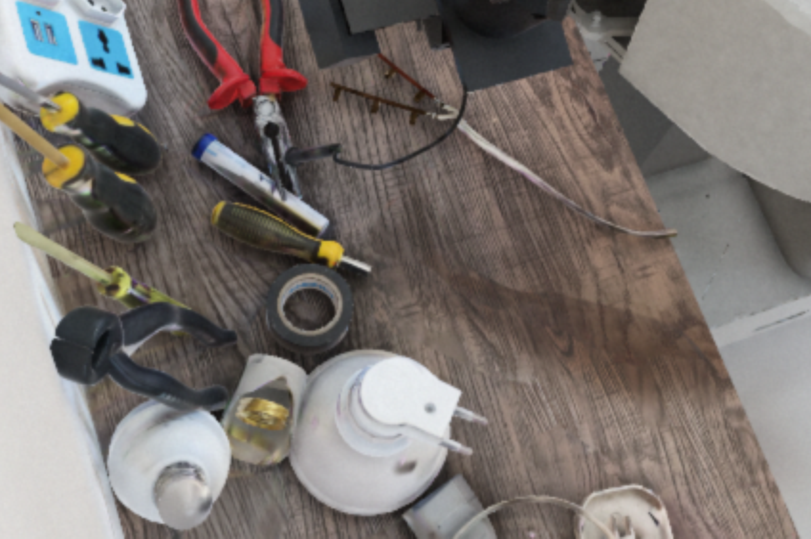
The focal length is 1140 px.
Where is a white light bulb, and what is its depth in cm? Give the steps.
Position in the image: (169, 490)
Edges: (111, 443), (225, 481)
Size in the image = √((225 − 111)² + (481 − 443)²) = 120 px
Physical size ≈ 6.0 cm
Distance from the camera = focal length × physical size ÷ size in the image = 1140 × 6.0 ÷ 120 = 57.0 cm
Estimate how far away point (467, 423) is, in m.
0.666
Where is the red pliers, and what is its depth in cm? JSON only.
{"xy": [194, 27], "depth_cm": 70.4}
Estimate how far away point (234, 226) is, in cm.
66.2
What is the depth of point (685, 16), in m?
0.458
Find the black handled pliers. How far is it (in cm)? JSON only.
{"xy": [100, 344], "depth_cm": 52.6}
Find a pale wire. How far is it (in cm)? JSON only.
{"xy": [482, 142], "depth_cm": 72.8}
